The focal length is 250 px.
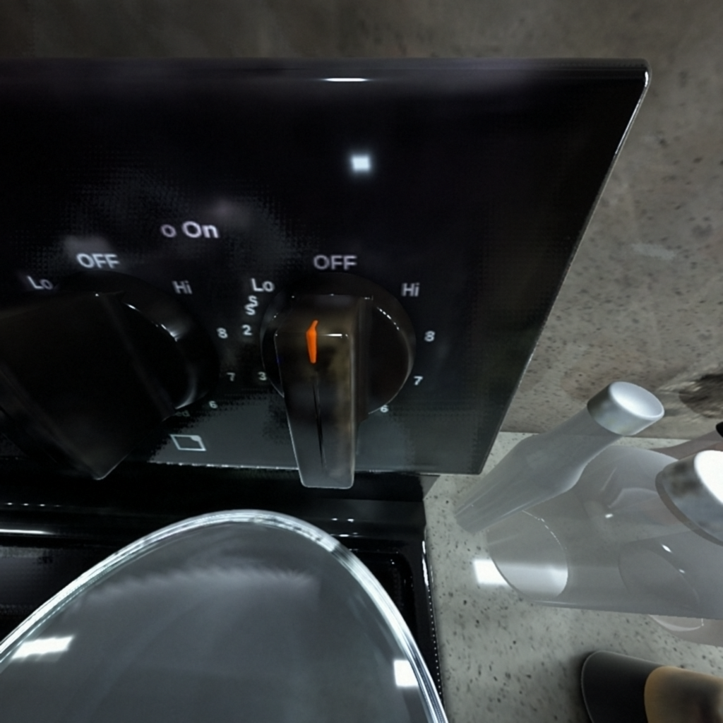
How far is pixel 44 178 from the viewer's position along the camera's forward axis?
0.214 ft

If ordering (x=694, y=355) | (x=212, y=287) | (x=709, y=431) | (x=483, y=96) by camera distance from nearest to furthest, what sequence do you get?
(x=483, y=96)
(x=212, y=287)
(x=694, y=355)
(x=709, y=431)

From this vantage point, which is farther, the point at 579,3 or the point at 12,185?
the point at 579,3

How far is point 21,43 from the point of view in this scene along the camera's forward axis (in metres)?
0.115

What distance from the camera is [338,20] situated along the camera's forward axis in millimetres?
106

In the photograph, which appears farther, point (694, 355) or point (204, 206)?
point (694, 355)

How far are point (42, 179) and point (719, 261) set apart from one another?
1.150 feet

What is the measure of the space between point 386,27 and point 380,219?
0.371 ft

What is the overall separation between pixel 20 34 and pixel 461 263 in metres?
0.224

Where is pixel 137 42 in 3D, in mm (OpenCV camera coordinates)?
(-102, -146, 113)

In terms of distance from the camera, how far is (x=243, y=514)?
17.8cm

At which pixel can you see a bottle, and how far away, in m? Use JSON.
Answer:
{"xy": [563, 450], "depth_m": 0.141}

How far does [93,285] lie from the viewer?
71 millimetres

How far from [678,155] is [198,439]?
288mm

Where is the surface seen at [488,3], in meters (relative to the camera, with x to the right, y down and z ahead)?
(0.052, -0.147, 0.102)

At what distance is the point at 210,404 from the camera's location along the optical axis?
4.13 inches

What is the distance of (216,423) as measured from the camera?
0.365 ft

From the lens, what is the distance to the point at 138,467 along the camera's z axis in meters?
0.193
